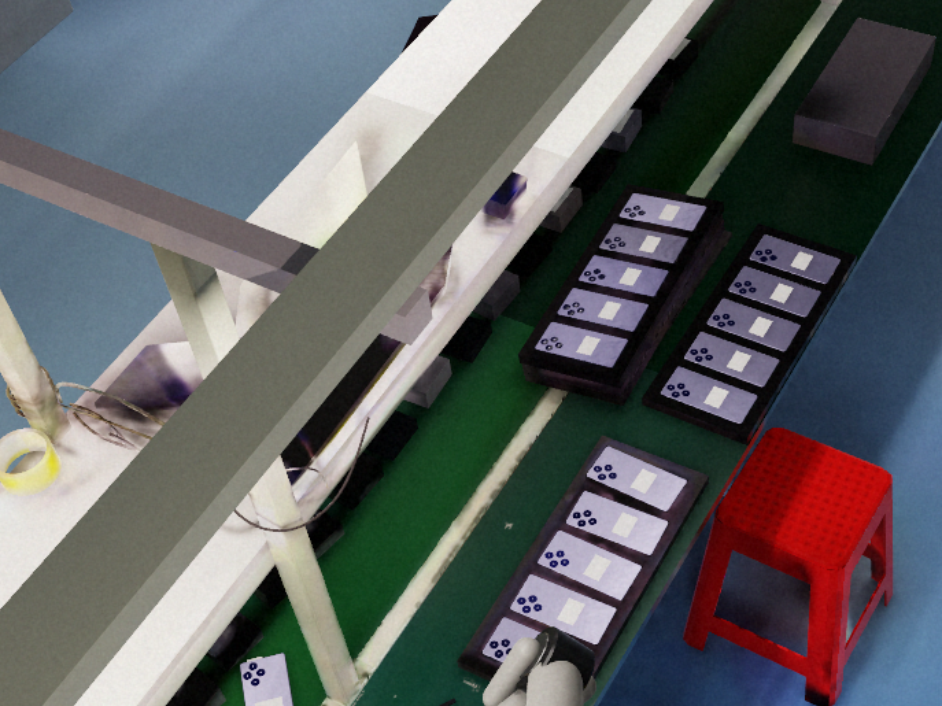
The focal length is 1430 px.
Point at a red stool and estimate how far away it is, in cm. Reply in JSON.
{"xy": [790, 502], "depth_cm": 282.1}
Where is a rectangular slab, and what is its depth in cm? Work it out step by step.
Location: (560, 516)
Endpoints: (534, 540), (637, 606)
Size in pixels = sqrt((637 - 534)**2 + (606 - 540)**2) = 122 px
Physical size ~ 21.3 cm
Distance from the camera = focal length * physical size / size in pixels = 1430 * 21.3 / 122 = 249.7 cm
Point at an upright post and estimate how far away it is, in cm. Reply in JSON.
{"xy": [296, 568], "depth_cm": 194.4}
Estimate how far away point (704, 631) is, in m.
3.10
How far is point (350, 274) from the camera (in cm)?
133.1
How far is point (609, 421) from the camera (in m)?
2.57
